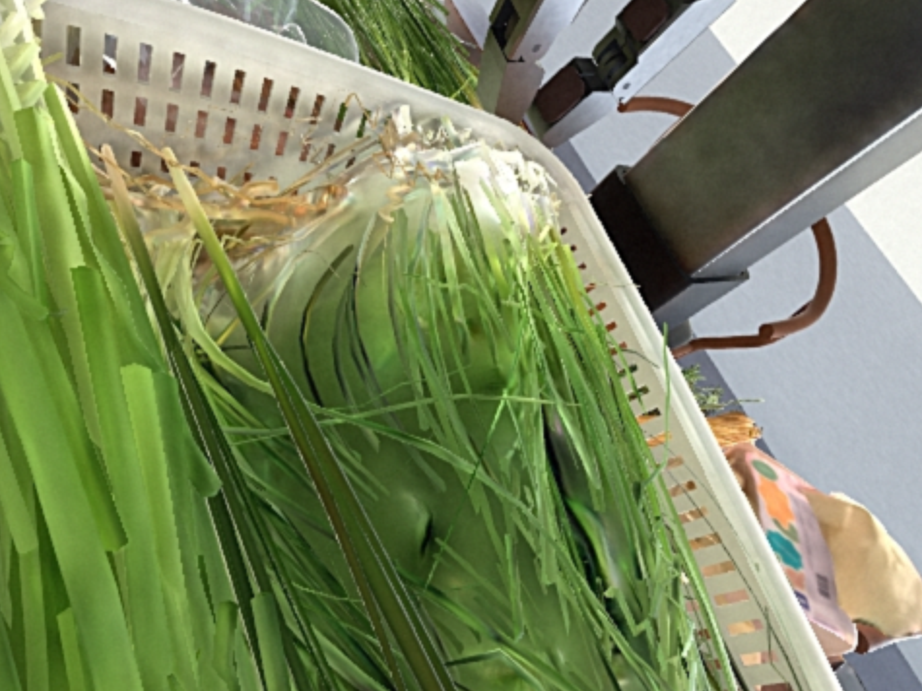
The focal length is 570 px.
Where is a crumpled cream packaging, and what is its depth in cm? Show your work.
Position in the image: (899, 598)
Edge pixels: (812, 489), (910, 636)
Apparent size = sqrt((910 - 812)^2 + (636 - 489)^2) = 177 px
Actual size ≈ 10.6 cm
Depth = focal length * actual size / apparent size = 570 * 10.6 / 177 = 34.1 cm
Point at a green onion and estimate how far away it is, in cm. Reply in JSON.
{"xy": [400, 608], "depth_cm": 15.0}
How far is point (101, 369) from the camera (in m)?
0.108
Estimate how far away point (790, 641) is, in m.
0.218
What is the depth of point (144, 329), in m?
0.136
